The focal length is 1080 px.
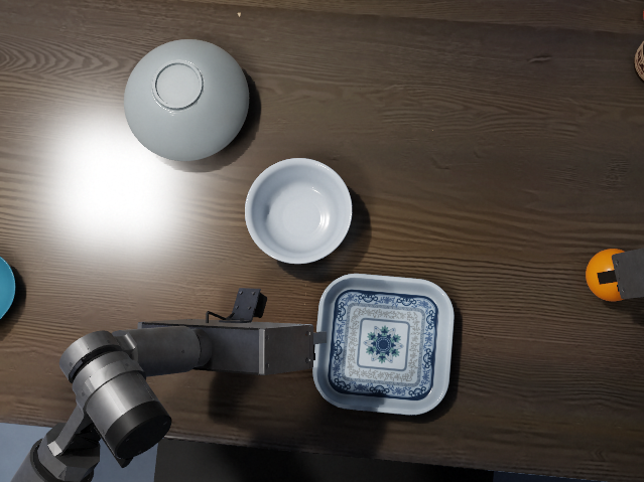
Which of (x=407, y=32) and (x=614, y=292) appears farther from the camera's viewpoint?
(x=407, y=32)

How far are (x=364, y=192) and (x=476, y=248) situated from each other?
0.143 meters

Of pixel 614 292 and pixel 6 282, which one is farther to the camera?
pixel 6 282

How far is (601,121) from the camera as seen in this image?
123.8 cm

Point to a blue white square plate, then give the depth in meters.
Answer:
(369, 333), 1.207 meters

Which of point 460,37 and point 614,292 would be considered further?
point 460,37

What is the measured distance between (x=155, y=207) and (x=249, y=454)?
508mm

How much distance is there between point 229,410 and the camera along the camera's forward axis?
3.961 feet

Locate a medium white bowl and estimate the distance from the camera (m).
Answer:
(297,219), 1.230 m

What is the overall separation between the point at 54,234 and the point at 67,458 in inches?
15.64

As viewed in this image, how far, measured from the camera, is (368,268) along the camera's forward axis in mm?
1224

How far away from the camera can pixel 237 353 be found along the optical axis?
992mm

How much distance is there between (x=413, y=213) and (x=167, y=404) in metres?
0.353

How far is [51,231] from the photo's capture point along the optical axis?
125.0 cm

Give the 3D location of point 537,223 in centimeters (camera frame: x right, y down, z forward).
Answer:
(24.5, -1.9, 122.3)

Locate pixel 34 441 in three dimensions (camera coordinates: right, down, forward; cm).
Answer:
(-51.8, 36.2, 194.1)

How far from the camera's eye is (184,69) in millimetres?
1182

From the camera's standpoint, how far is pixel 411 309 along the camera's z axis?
3.966 ft

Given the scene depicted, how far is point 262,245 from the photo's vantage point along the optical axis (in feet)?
3.881
